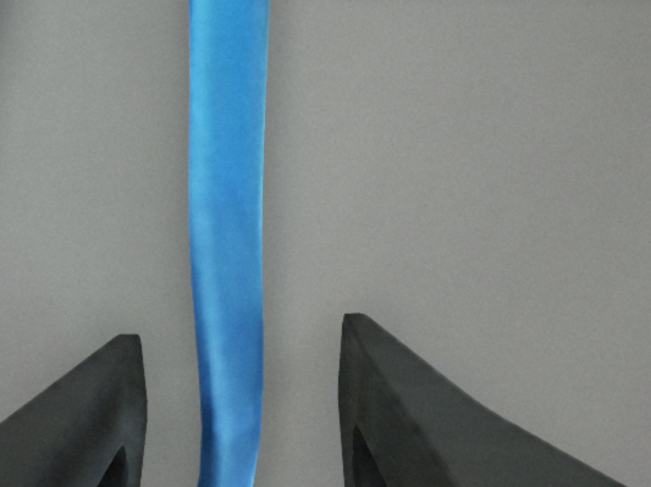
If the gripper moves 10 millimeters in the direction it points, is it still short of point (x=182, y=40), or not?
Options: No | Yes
Yes

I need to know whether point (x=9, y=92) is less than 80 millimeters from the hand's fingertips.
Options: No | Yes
Yes

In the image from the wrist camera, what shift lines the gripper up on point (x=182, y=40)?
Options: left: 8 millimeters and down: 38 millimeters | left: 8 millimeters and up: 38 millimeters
left: 8 millimeters and up: 38 millimeters

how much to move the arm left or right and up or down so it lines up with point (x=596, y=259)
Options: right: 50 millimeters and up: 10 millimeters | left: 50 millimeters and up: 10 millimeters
right: 50 millimeters and up: 10 millimeters

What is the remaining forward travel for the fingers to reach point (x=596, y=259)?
11 millimeters

